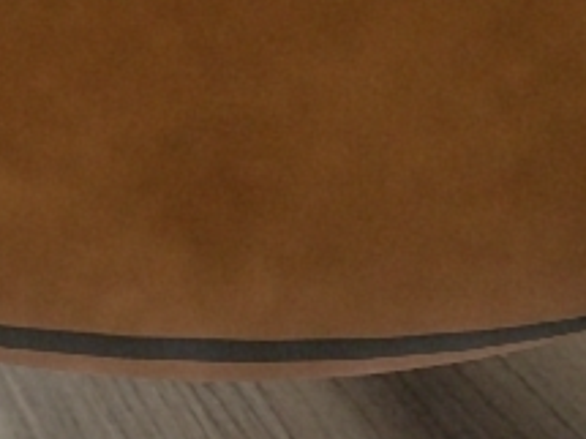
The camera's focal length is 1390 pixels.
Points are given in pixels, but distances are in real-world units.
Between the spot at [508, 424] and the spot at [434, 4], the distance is 38.1 centimetres.
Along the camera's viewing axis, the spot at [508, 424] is 40.2 centimetres out.
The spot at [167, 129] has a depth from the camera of 3.4 centimetres.
